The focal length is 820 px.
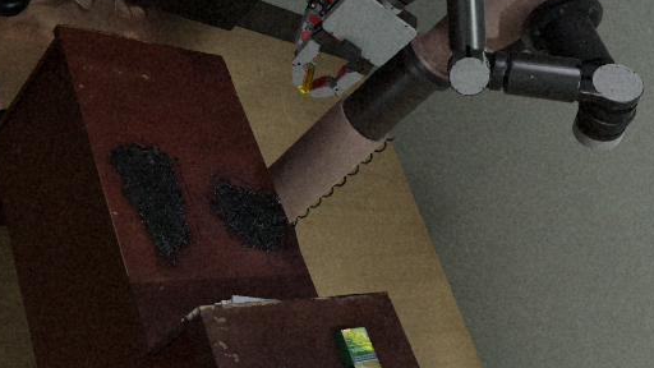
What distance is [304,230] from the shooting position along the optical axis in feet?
10.051

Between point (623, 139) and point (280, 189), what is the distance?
143.9cm

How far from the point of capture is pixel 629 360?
9.412 feet

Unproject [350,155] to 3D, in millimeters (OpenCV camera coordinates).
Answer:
(59, -73, 2075)

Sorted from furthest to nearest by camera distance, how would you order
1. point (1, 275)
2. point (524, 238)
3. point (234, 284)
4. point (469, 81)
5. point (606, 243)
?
point (524, 238), point (606, 243), point (1, 275), point (234, 284), point (469, 81)

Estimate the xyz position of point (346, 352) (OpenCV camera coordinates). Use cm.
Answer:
(3.3, 28.5, 140.4)

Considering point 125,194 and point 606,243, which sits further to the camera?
point 606,243

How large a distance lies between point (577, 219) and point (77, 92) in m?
2.076

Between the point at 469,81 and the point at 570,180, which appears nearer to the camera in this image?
the point at 469,81

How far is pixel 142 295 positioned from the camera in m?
1.427

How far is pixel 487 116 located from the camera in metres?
3.440

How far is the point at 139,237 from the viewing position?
1.496 m

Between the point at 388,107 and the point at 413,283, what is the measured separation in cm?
147.6

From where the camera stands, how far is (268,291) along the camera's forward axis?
1.633 metres

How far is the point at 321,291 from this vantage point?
2933 mm

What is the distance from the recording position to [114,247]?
146.6 centimetres

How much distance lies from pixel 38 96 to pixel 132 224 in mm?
445
